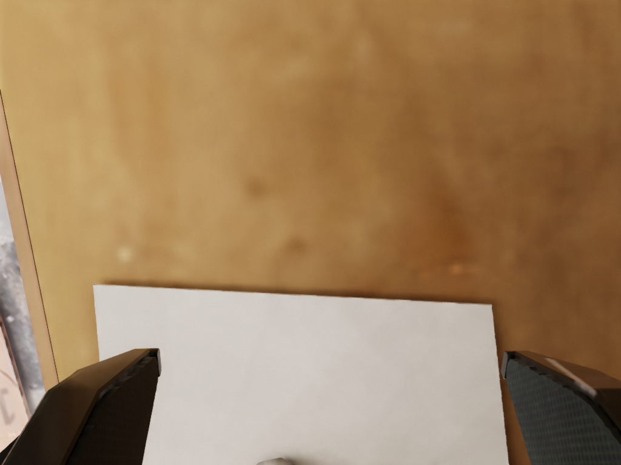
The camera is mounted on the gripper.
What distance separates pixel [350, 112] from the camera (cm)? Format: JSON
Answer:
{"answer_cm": 17.3}
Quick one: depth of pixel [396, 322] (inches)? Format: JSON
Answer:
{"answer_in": 7.2}
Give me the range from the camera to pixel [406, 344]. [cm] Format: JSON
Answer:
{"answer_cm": 18.4}
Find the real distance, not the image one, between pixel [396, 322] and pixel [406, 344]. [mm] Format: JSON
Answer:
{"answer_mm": 8}
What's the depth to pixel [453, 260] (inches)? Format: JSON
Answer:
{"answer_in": 7.2}
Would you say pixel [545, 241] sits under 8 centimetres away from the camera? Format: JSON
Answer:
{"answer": false}
